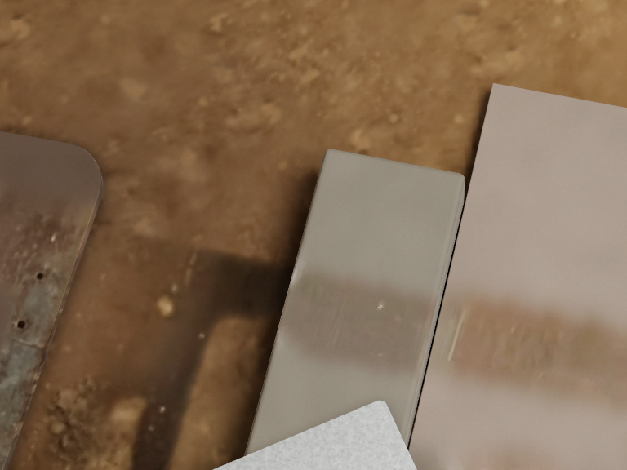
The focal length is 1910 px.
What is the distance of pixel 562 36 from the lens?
1.63m

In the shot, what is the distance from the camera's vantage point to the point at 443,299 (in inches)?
59.91

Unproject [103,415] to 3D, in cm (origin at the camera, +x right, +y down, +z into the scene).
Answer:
(-16.6, 14.3, 151.5)

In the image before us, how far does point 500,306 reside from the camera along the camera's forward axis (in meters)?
1.52

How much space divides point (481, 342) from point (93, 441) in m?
0.32

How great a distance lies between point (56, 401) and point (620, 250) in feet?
1.53

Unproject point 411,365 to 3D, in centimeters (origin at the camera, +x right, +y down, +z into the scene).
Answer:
(7.5, 10.0, 146.5)

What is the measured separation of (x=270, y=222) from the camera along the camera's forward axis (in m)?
1.58

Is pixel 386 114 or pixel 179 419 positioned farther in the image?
pixel 386 114

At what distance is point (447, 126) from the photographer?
160.4 centimetres

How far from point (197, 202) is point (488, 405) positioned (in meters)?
0.30

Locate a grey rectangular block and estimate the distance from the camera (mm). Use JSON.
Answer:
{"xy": [371, 206], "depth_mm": 1522}

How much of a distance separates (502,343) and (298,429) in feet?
0.59

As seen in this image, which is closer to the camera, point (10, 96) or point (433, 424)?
point (433, 424)

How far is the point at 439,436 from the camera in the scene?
1.48 meters

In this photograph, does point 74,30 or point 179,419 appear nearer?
point 179,419

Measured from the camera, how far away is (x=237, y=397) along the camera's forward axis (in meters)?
1.51

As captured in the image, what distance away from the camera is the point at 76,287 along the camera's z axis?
61.46 inches
